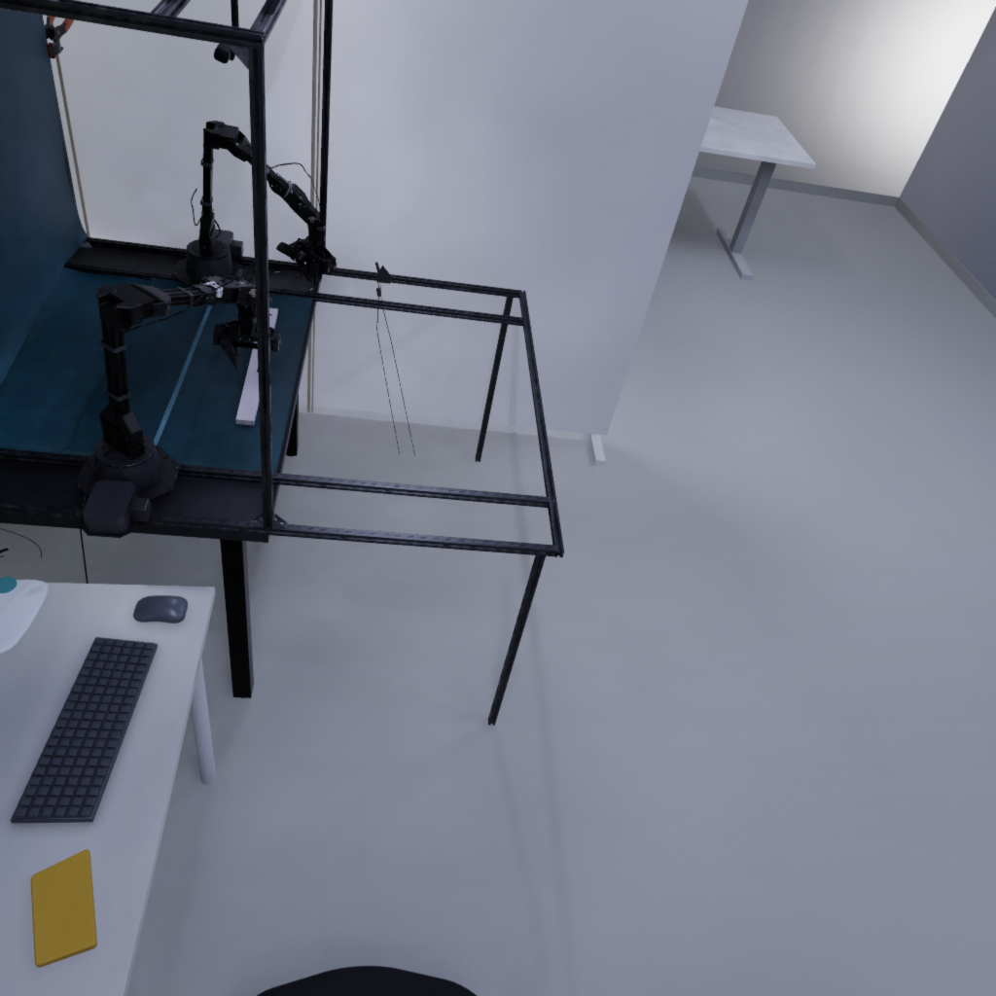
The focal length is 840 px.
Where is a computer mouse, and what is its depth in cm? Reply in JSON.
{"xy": [150, 613], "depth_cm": 166.0}
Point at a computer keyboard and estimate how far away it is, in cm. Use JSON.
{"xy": [64, 792], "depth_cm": 138.4}
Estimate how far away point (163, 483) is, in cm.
189.1
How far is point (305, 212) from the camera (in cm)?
245.0
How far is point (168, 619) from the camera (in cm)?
166.4
